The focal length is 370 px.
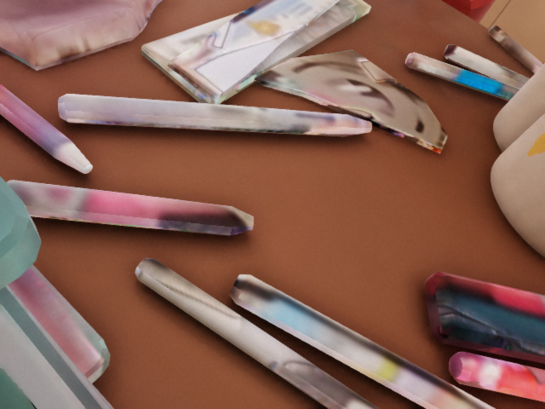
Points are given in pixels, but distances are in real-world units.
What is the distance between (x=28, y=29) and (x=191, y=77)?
69 mm

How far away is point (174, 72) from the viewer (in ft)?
0.57

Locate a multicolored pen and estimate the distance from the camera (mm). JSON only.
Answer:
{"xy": [409, 383], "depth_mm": 114}

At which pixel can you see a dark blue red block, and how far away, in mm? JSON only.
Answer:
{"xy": [475, 316], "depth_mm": 130}

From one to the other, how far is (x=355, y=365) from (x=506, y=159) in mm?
135

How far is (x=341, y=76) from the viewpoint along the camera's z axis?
8.25 inches

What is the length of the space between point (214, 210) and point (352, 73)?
0.13m

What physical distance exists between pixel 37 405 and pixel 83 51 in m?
0.19

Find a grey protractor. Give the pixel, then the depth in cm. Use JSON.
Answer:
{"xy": [370, 98], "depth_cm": 20.4}

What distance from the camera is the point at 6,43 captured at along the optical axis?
0.16m

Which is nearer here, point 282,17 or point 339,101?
point 339,101

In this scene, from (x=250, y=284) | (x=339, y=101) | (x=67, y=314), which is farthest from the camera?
(x=339, y=101)

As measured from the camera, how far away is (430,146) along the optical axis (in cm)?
19.5

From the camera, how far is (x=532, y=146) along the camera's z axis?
170mm

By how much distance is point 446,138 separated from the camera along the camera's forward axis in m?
0.20

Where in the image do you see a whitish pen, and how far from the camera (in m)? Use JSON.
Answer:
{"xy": [104, 112], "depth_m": 0.146}

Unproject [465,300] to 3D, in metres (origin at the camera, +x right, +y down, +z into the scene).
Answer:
(0.068, 0.034, 0.133)

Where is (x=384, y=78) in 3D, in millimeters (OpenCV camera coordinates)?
(65, -73, 219)

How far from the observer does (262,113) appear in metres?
0.17

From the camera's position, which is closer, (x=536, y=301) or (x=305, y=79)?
(x=536, y=301)

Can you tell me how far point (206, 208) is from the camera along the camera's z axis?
5.12 inches

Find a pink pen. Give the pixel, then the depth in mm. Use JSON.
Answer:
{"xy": [220, 221], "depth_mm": 130}
